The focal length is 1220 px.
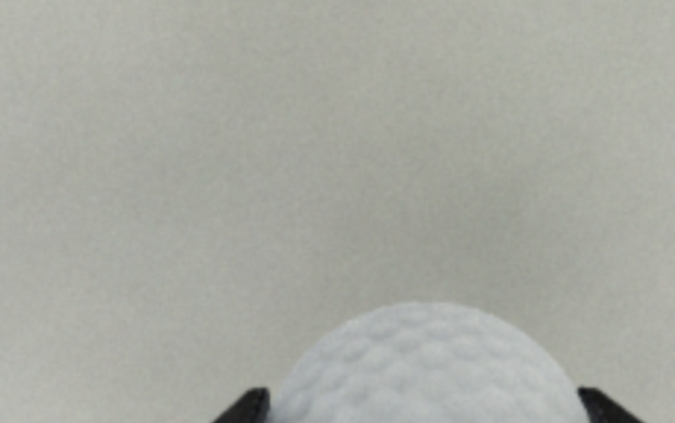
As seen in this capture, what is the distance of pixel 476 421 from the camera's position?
0.138 metres

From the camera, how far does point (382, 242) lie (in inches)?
14.22

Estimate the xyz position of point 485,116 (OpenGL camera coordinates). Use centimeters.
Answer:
(4.6, 2.9, -37.4)

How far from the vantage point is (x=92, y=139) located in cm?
38.0

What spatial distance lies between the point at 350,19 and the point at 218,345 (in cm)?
11.3

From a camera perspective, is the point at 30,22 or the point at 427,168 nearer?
the point at 427,168

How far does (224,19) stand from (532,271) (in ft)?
0.420

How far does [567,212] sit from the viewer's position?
0.360 m

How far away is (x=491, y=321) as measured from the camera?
15.2 centimetres

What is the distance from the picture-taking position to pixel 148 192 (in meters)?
0.372

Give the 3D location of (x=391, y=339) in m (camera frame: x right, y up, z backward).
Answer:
(0.006, -0.015, -0.146)

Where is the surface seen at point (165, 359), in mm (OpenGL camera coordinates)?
(-49, -42, -353)

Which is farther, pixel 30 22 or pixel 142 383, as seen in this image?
pixel 30 22

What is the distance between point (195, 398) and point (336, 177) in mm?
77

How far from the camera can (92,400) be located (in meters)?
0.350

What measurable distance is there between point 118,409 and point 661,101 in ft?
0.610

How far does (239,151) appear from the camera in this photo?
375 mm

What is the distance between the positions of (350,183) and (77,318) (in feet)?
0.293

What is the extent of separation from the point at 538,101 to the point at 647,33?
0.042m

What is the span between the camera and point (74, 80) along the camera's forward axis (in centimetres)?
38.7
